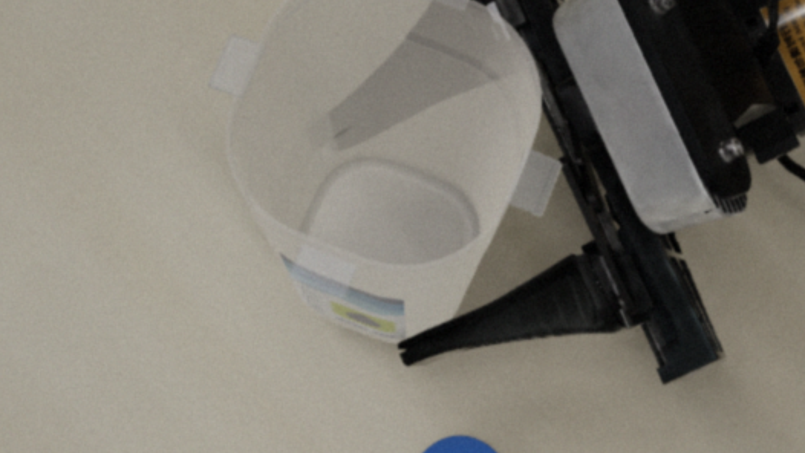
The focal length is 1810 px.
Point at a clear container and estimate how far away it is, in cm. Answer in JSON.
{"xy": [395, 199], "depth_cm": 61.5}
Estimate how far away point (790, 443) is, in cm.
64.5
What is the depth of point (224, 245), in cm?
64.7
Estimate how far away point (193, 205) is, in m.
0.649
